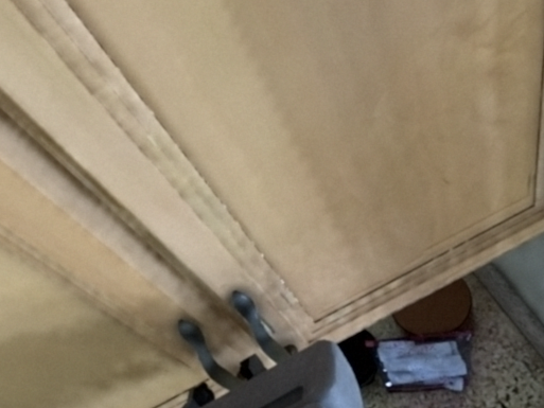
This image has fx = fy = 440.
For this image, determine the depth of the clear plastic bag near column 409, row 366. Reply in plain English.
Answer: The distance from the camera to the clear plastic bag near column 409, row 366 is 31.5 inches.
In this image, which is closer: the surface at column 339, row 325 or the surface at column 152, row 177? Reply in plain English.
Answer: Comparing the surface at column 339, row 325 with the surface at column 152, row 177, the nearer to the camera is the surface at column 152, row 177.
How much more depth does the surface at column 338, row 201 have than the surface at column 152, row 77? Reply in plain English.
Answer: From the camera, the surface at column 338, row 201 is more distant than the surface at column 152, row 77 by 3.6 inches.
Between the surface at column 161, row 372 and the surface at column 155, row 15, what's closest to the camera? Reply in plain English.
Answer: Between the surface at column 161, row 372 and the surface at column 155, row 15, the one closer to the camera is the surface at column 155, row 15.
At what distance from the camera does the surface at column 268, row 76 appear? Reply in plain English.
Answer: The range from the camera to the surface at column 268, row 76 is 9.8 inches.
Estimate the distance that separates the clear plastic bag near column 409, row 366 and the surface at column 338, row 201. Reply in plain English.
Answer: Taking depth into account, the clear plastic bag near column 409, row 366 and the surface at column 338, row 201 are 24.1 inches apart.
